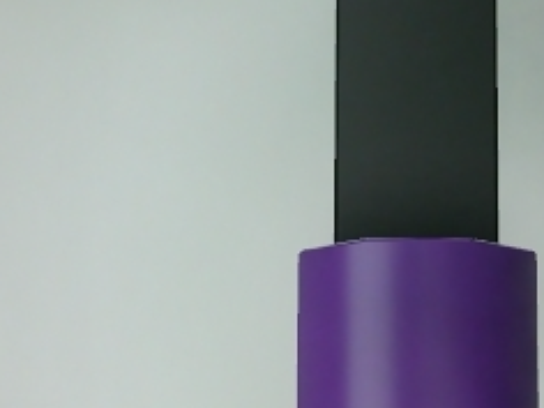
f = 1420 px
Input: Need the closer of pixel (335, 397) and pixel (240, 157) to the camera.
Output: pixel (335, 397)
Input: Along the viewing direction, how far away is pixel (257, 402)?
Output: about 19.7cm
Input: ok so pixel (28, 402) and pixel (429, 266), which one is further away from the camera in this shot
Output: pixel (28, 402)
Input: What's the 3D distance pixel (28, 402) to pixel (240, 157)?
Output: about 4.6cm
Input: Of the two, pixel (93, 84) and pixel (344, 194), which one is farther back?
Output: pixel (93, 84)
Input: Estimate the distance that separates pixel (257, 402) and pixel (335, 397).
Output: about 10.7cm
Input: Find the distance between pixel (429, 266) and pixel (344, 194).
Output: about 1.5cm
